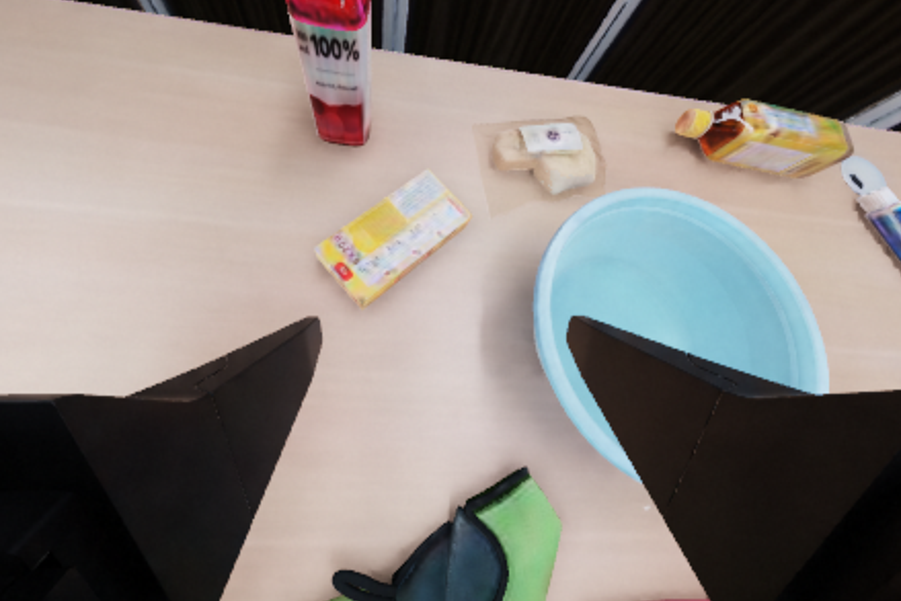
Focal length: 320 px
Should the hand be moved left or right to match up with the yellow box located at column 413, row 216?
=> left
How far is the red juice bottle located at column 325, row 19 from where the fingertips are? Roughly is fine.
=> 26 cm
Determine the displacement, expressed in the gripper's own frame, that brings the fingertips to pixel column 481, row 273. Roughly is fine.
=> right by 6 cm; down by 6 cm; forward by 23 cm
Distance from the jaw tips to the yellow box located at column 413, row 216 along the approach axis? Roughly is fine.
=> 23 cm
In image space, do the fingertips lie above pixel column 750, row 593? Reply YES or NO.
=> YES
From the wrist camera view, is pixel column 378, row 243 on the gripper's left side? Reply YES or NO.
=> YES
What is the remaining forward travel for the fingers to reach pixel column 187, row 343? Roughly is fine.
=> 15 cm
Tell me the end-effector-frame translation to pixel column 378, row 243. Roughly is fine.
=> left by 5 cm; down by 2 cm; forward by 21 cm
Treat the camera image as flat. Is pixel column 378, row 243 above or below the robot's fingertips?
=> above
